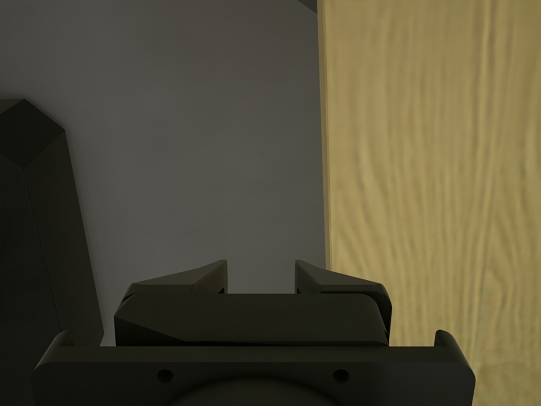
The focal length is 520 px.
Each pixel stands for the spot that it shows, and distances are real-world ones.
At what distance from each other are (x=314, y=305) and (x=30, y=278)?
0.859 meters

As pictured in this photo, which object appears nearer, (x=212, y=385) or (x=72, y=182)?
(x=212, y=385)

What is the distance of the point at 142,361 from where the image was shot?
118 millimetres

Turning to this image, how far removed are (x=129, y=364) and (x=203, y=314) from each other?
25 mm

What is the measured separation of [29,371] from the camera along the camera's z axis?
0.966 metres

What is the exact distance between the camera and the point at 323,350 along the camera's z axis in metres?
0.122

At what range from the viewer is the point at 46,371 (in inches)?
4.66

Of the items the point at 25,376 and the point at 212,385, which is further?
the point at 25,376

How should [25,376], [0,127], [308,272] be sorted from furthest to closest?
[25,376] > [0,127] > [308,272]

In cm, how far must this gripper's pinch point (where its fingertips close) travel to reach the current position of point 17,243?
75.3

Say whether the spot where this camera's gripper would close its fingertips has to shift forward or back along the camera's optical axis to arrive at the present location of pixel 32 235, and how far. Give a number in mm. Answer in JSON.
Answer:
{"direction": "forward", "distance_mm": 625}

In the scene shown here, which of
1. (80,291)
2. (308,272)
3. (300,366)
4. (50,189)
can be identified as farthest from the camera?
(80,291)

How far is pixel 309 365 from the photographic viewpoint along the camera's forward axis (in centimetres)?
11.8

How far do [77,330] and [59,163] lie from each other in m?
0.326

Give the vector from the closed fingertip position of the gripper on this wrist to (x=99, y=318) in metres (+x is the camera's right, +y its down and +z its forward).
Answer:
(-0.376, 0.227, 0.939)

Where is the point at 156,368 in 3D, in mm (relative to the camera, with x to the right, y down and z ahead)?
(-26, 37, 118)

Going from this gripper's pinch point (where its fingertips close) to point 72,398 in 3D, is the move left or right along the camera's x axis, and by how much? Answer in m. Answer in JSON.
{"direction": "left", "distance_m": 0.042}

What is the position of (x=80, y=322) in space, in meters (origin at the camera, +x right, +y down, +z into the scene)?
(-0.376, 0.237, 1.032)

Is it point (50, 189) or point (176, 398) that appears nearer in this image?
point (176, 398)

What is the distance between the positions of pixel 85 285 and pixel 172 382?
1025mm

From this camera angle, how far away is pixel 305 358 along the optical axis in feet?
0.390

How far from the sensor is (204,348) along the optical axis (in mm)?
122

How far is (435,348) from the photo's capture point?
4.82 inches

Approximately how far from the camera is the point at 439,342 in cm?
12.7

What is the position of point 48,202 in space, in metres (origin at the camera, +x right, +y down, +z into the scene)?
(-0.381, -0.001, 0.897)

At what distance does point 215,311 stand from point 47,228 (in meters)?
0.834

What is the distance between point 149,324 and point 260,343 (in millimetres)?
30
